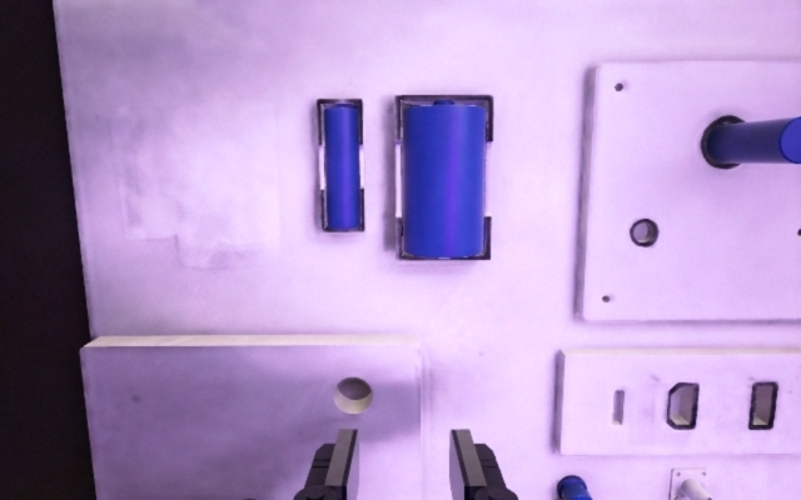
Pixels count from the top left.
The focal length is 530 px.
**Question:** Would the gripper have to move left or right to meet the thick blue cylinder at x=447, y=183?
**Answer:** right

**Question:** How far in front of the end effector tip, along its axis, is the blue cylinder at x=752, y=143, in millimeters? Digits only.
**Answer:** 24

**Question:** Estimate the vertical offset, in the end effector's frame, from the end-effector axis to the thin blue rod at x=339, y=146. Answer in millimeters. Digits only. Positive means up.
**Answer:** 111

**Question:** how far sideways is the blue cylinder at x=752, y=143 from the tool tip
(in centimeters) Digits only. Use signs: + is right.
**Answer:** 13

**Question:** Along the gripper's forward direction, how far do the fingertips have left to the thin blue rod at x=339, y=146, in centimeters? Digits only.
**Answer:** 5

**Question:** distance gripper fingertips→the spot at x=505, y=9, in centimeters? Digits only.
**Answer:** 18

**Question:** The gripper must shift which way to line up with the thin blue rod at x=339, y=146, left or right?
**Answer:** left

